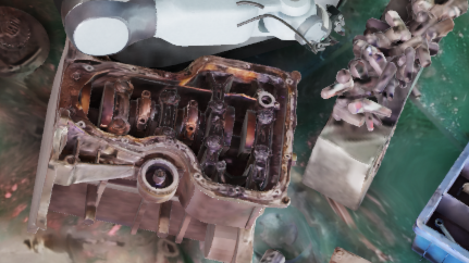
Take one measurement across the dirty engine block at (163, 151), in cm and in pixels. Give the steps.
True span ≈ 44.8 cm
Endpoints: (43, 130), (290, 174)
Apparent span = √((290 - 43)² + (174 - 130)²) = 251 px
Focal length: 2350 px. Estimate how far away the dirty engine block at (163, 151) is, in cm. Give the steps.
Depth = focal length × true span / apparent span = 2350 × 44.8 / 251 = 419.4 cm
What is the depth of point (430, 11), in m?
4.576
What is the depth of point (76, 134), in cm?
411.9
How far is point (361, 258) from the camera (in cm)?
437.2
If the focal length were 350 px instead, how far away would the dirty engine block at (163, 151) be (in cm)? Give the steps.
Depth = focal length × true span / apparent span = 350 × 44.8 / 251 = 62.5 cm
